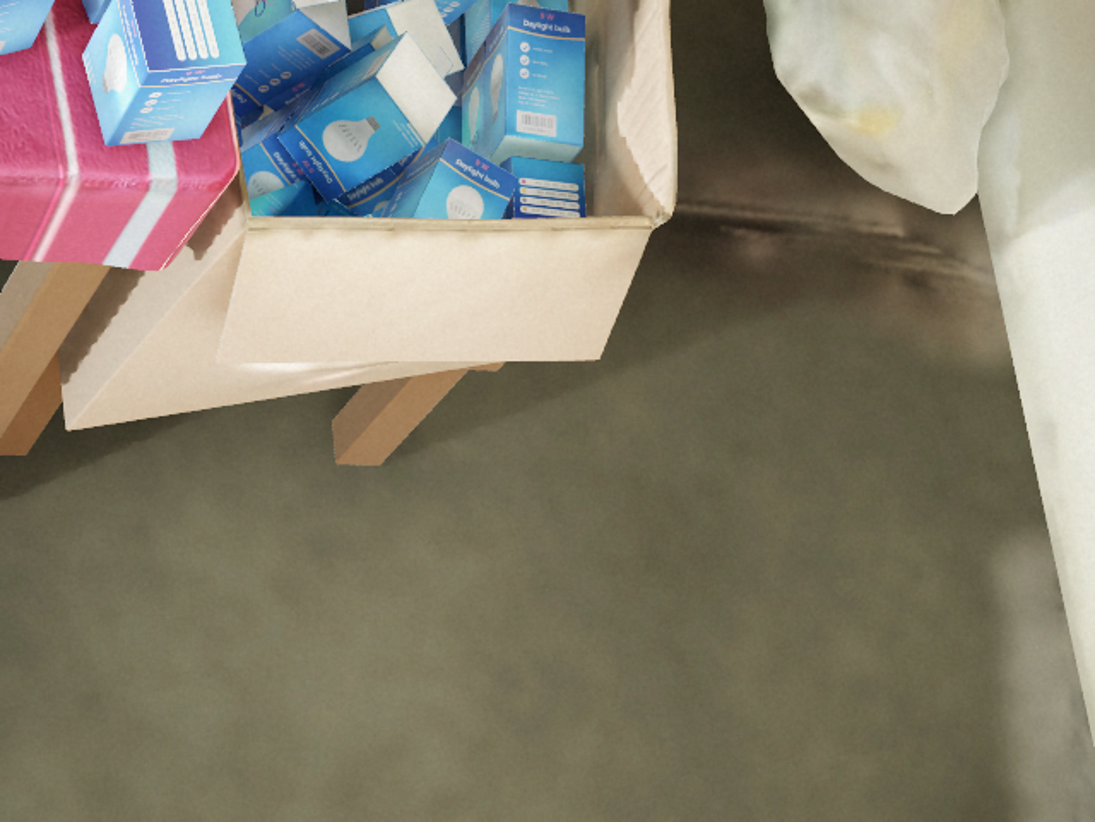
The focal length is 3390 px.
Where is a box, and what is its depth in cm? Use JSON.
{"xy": [375, 119], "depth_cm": 256.1}
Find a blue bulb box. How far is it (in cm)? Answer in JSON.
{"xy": [177, 59], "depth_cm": 215.3}
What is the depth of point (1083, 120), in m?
3.296
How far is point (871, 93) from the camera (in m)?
3.102
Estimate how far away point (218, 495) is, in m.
3.038
